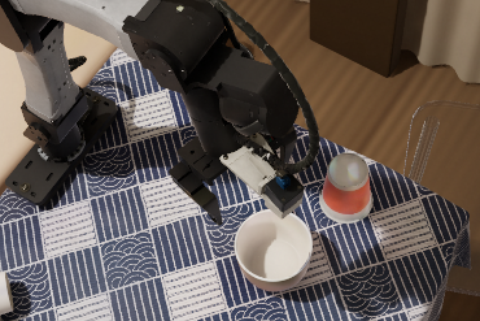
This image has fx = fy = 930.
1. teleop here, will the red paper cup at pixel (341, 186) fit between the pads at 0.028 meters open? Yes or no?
No.
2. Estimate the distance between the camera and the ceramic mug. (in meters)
Around 1.3 meters.
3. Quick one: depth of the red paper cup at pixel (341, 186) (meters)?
Around 1.3 meters.
